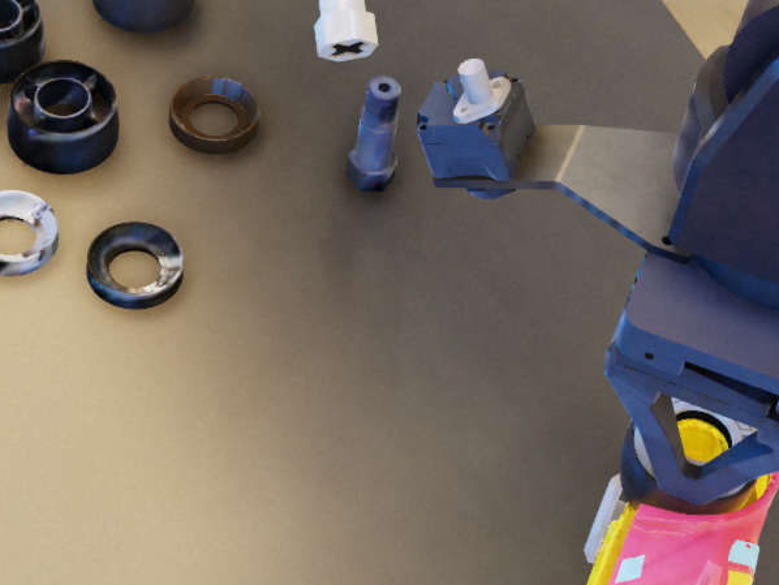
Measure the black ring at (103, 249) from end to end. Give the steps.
Actual size ≈ 3.8 cm
Endpoints: (86, 265), (183, 265)
Apparent size = 183 - 86 = 97 px
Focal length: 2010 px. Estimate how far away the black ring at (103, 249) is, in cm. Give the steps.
Distance = focal length × actual size / apparent size = 2010 × 3.8 / 97 = 78.7 cm
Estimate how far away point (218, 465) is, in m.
0.746
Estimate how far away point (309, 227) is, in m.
0.827
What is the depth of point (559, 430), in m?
0.766
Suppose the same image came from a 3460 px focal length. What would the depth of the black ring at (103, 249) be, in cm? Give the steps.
Distance = focal length × actual size / apparent size = 3460 × 3.8 / 97 = 135.5 cm
